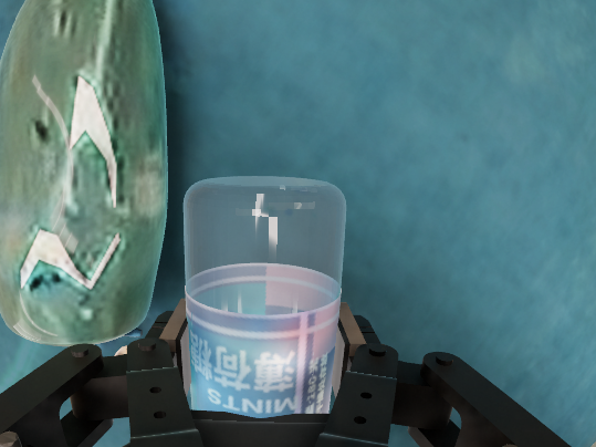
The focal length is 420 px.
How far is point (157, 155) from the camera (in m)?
0.175
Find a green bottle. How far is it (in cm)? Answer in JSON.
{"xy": [93, 211], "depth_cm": 15.3}
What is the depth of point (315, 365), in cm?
12.5
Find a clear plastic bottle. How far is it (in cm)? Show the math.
Location: (238, 340)
Edge pixels: (186, 297), (340, 297)
Size in pixels = 340 − 186 = 154 px
Physical size ≈ 4.7 cm
Distance from the camera = focal length × physical size ÷ size in pixels = 420 × 4.7 ÷ 154 = 12.8 cm
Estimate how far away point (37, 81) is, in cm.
13.7
